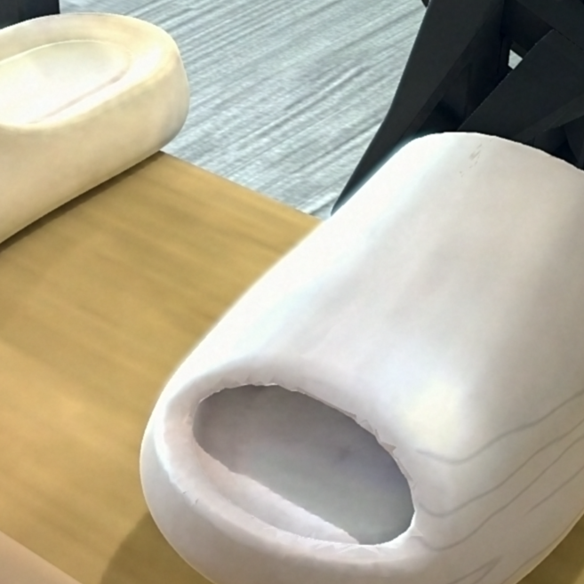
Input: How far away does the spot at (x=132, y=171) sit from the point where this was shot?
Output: 65.6 cm
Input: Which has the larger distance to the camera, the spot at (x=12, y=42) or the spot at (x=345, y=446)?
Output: the spot at (x=12, y=42)
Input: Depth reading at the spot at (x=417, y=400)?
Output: 40.4 cm
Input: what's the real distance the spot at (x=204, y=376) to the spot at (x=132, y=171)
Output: 23.4 cm
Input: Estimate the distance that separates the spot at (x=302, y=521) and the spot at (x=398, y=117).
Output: 13.2 cm
